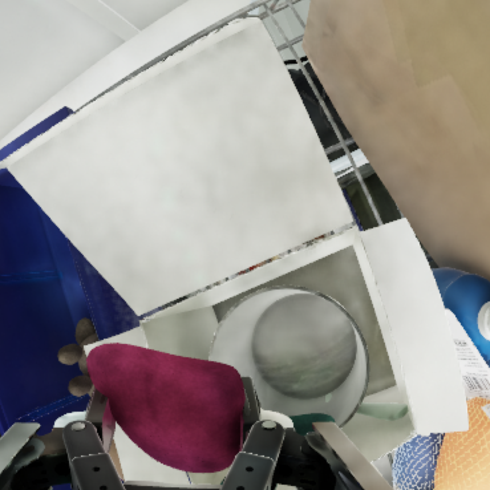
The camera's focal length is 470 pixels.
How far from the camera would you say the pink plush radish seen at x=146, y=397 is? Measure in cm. The pink plush radish seen at x=146, y=397 sits about 17.2 centimeters away.
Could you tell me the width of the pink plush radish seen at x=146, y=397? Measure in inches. About 2.1 inches, judging by the image.
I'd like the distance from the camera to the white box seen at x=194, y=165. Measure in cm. About 21.0 centimeters from the camera.
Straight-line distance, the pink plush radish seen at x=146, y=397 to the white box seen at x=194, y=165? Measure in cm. Straight line: 10.9 centimeters.
